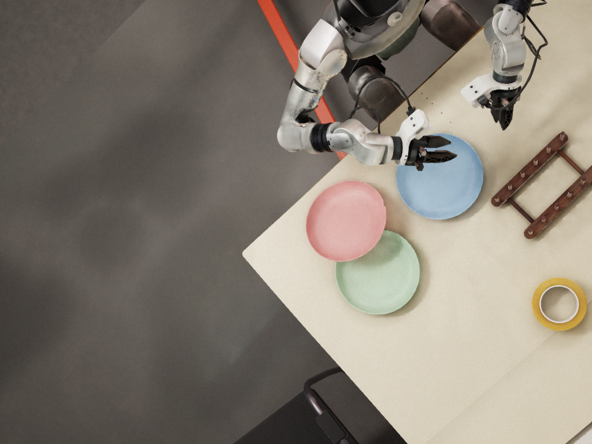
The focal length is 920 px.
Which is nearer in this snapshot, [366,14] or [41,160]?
[366,14]

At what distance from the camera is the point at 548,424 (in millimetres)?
1974

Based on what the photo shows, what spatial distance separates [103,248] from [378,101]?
1.262 meters

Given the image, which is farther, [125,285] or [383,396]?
[125,285]

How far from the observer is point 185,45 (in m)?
3.071

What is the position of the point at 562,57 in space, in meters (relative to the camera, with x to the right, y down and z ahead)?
(0.583, -0.360, 2.017)

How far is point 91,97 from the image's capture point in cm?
314.5

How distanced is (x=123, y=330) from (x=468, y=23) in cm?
155.0

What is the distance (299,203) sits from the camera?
214.2 cm

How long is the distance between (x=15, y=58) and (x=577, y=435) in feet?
7.417

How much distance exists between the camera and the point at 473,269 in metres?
2.034

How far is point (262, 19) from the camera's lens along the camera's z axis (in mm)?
3010

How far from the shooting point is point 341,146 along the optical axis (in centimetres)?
185.6

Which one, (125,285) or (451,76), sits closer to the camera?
(451,76)

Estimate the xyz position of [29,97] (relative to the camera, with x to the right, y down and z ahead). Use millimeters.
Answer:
(-926, -434, 3204)

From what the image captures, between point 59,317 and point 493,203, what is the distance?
1696 mm

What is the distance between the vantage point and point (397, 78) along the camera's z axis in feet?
9.468
